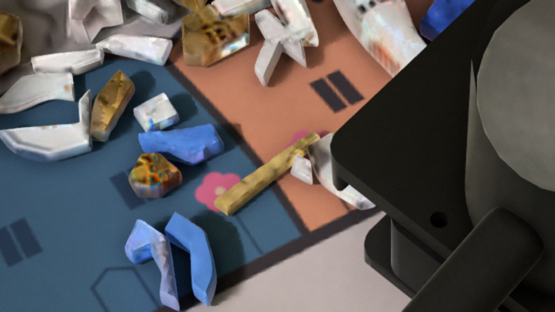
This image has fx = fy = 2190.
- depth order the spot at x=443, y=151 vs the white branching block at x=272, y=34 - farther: The white branching block at x=272, y=34
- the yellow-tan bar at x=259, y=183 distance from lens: 59.3 cm
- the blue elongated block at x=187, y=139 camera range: 59.7 cm
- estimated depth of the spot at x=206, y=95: 61.3 cm
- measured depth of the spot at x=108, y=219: 59.4 cm
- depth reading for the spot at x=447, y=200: 46.5 cm
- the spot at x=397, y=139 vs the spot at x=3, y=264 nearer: The spot at x=397, y=139
